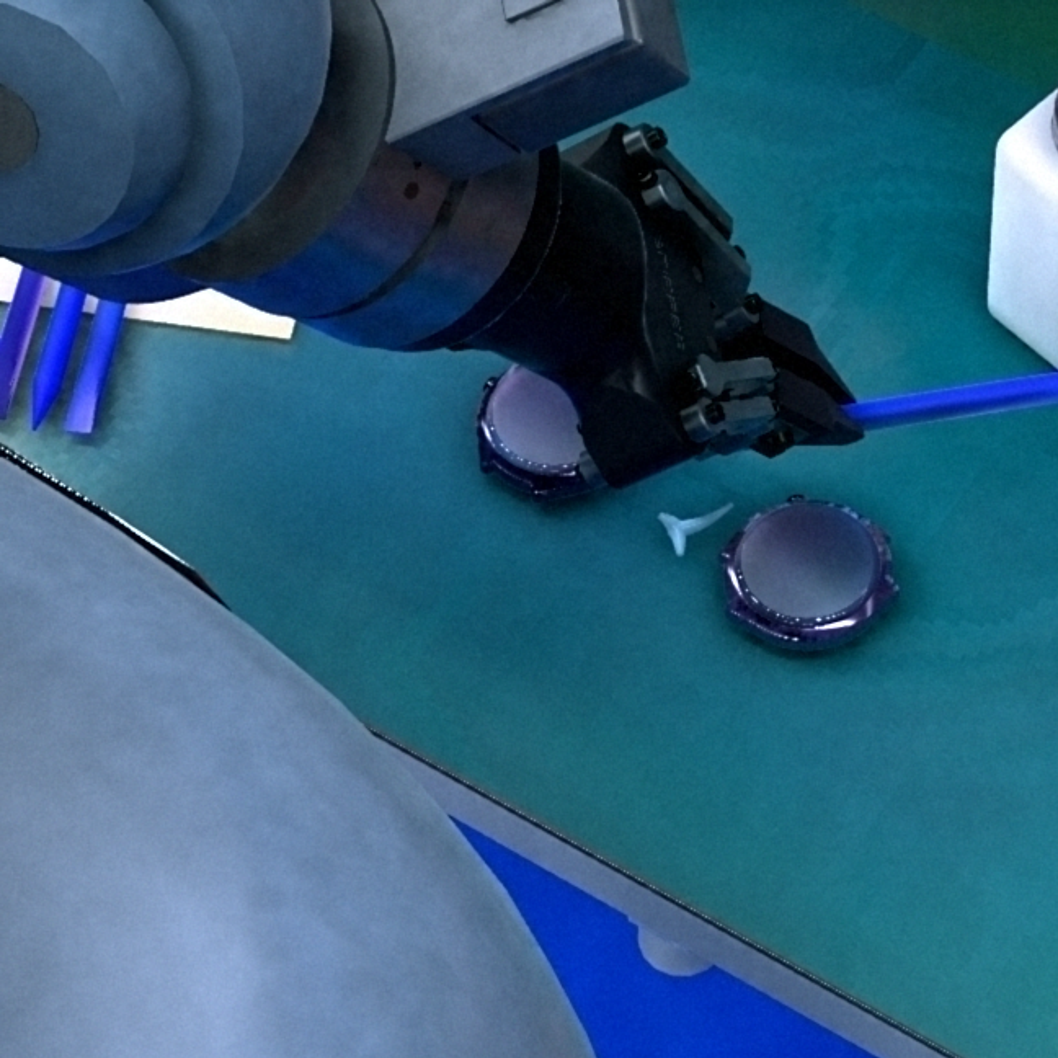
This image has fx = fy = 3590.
Edge to edge, the dark watch near x=809, y=569 spans 0.05 m.
From the lens, the dark watch near x=809, y=569 is about 1.01 m away.
